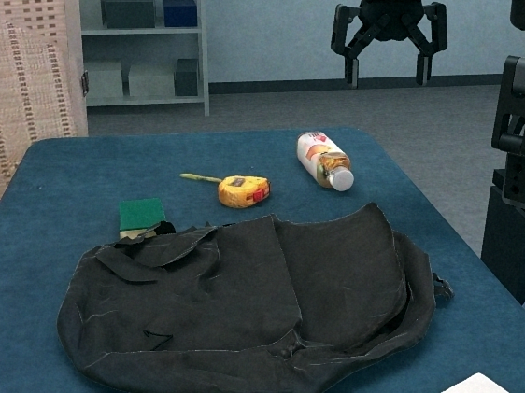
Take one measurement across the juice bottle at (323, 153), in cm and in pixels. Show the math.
Actual size ≈ 6.9 cm
Opposite edges: (307, 170), (334, 143)
Size in the image = √((334 − 307)² + (170 − 143)²) = 38 px
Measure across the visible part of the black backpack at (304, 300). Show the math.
Actual size ≈ 46.6 cm
Opposite edges: (56, 323), (451, 287)
Size in the image = √((451 − 56)² + (323 − 287)²) = 397 px
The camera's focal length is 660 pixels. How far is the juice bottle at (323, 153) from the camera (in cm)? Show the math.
Depth = focal length × actual size / size in the image = 660 × 6.9 / 38 = 119.8 cm
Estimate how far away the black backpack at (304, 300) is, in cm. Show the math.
Depth = focal length × actual size / size in the image = 660 × 46.6 / 397 = 77.5 cm
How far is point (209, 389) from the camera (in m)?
0.646
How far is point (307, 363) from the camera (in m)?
0.674
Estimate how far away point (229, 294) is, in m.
0.800
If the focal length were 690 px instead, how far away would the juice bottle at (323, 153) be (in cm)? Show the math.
Depth = focal length × actual size / size in the image = 690 × 6.9 / 38 = 125.3 cm
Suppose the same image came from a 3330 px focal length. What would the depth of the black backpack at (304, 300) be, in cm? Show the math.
Depth = focal length × actual size / size in the image = 3330 × 46.6 / 397 = 390.9 cm
